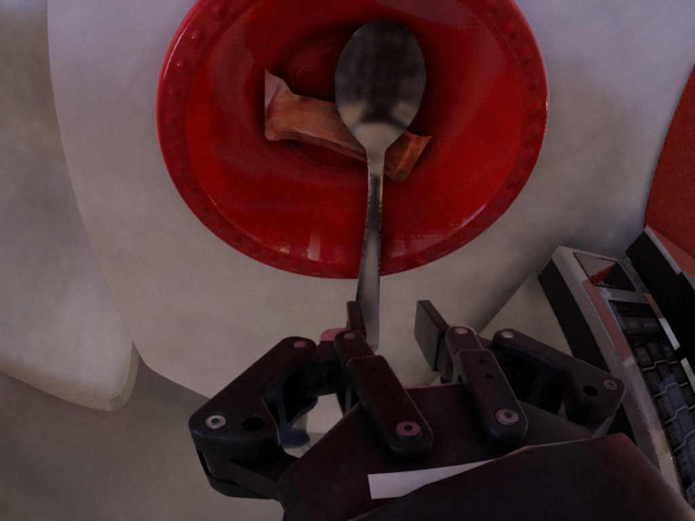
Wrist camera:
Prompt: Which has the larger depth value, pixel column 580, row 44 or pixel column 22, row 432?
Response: pixel column 22, row 432

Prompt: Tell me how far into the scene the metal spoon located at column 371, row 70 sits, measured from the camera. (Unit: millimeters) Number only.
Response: 121

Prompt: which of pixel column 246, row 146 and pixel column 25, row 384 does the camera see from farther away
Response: pixel column 25, row 384

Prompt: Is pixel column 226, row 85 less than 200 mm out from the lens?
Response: yes

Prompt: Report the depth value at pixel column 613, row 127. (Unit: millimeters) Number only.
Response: 152

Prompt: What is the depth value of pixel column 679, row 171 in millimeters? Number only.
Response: 168

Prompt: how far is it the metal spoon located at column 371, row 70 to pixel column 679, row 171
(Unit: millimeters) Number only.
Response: 260

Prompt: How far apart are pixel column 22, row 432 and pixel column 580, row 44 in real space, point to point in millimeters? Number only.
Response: 838

